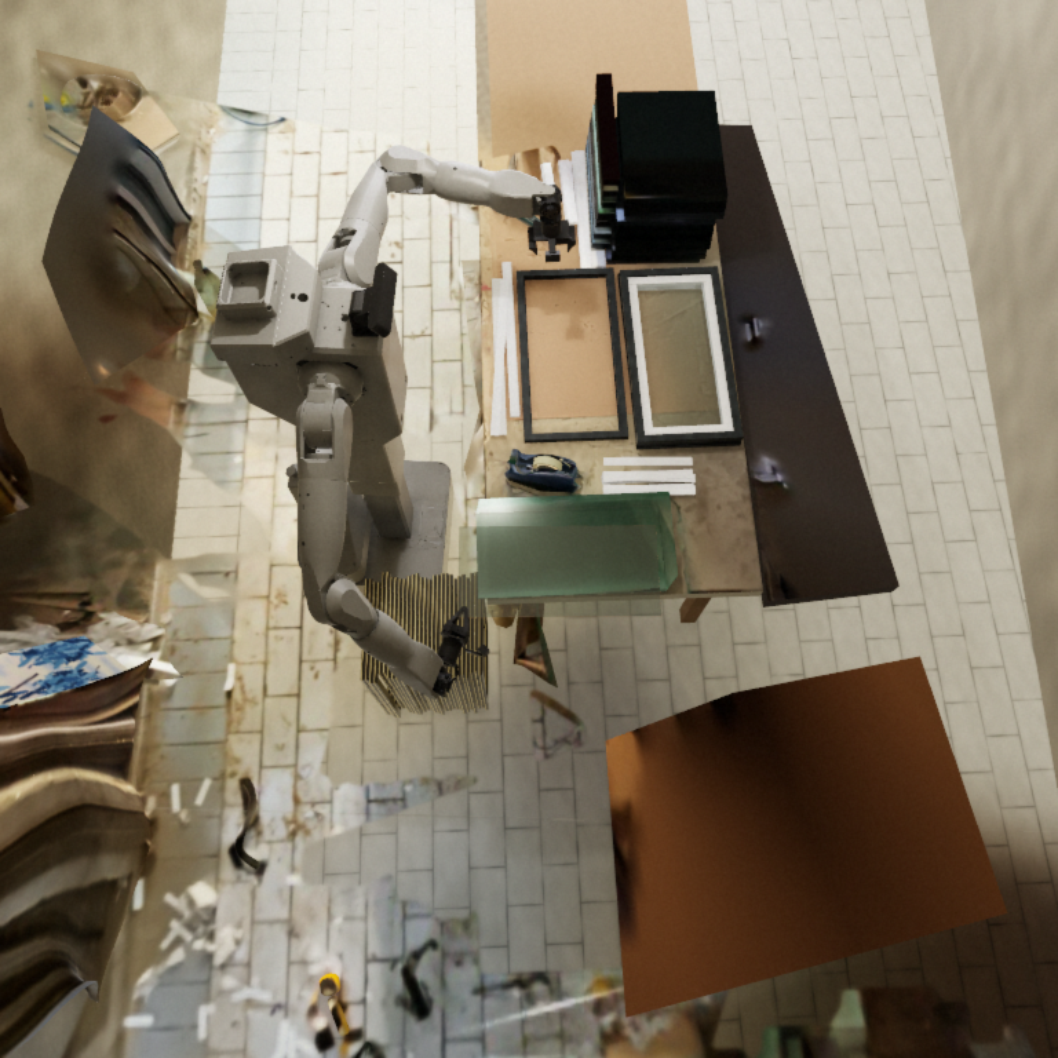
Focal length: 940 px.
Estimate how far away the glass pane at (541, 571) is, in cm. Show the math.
Real size ~ 56.3 cm
Edges: (458, 572), (658, 570)
Apparent size = sqrt((658 - 458)**2 + (572 - 570)**2) = 200 px
Distance from the camera = focal length * real size / apparent size = 940 * 56.3 / 200 = 264.6 cm
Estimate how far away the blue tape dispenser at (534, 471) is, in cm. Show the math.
Real size ~ 22.2 cm
Edges: (509, 467), (580, 478)
Apparent size = sqrt((580 - 509)**2 + (478 - 467)**2) = 72 px
Distance from the camera = focal length * real size / apparent size = 940 * 22.2 / 72 = 289.8 cm
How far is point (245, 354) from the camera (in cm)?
212.8
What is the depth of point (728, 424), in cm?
283.8
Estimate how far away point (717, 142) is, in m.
2.88
